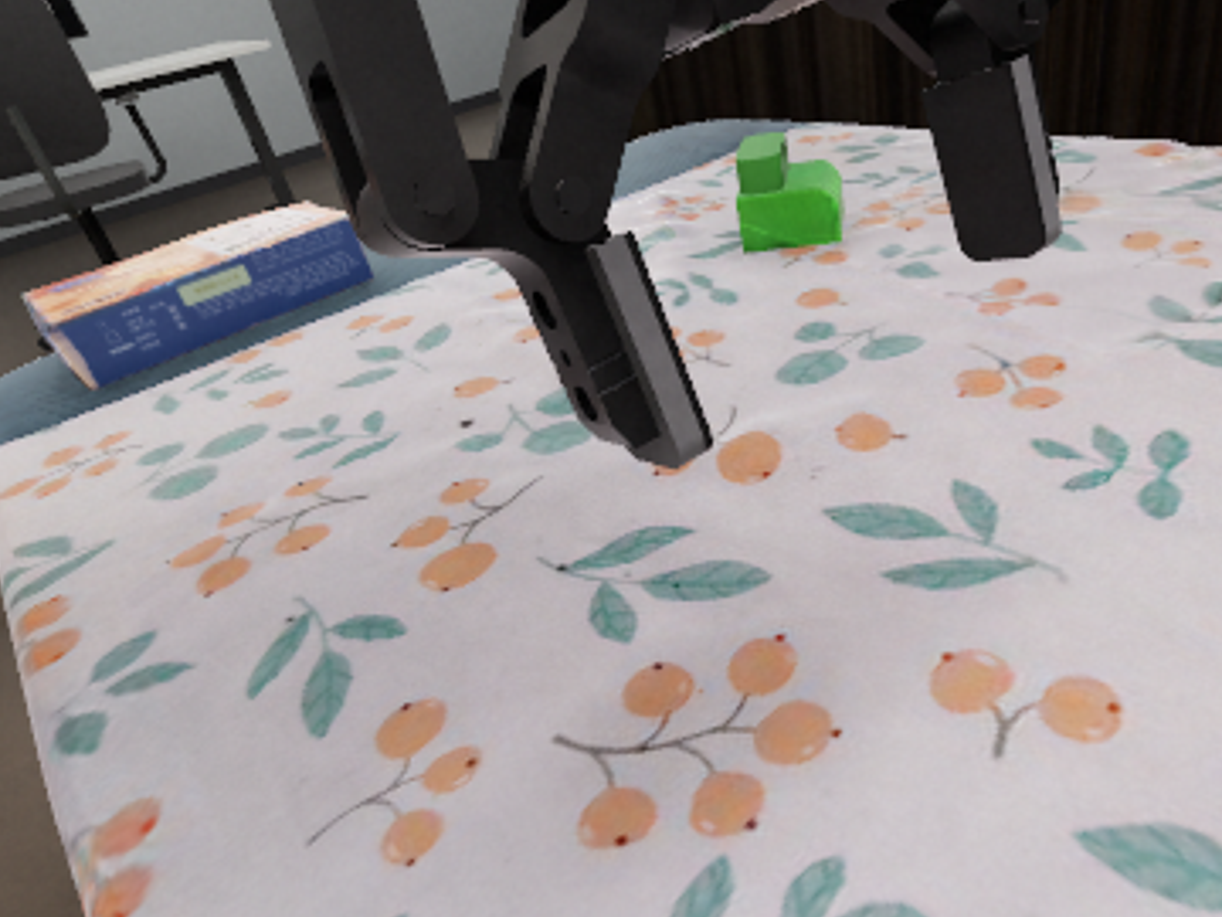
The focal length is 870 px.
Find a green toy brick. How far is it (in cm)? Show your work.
Position in the image: (785, 195)
Endpoints: (782, 133), (795, 247)
Size in pixels = √((795 - 782)² + (247 - 133)²) = 115 px
True size ≈ 7.4 cm
Depth = focal length × true size / size in pixels = 870 × 7.4 / 115 = 56.0 cm
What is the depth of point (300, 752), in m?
0.27
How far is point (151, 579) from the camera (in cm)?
36.1
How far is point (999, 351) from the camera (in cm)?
39.8
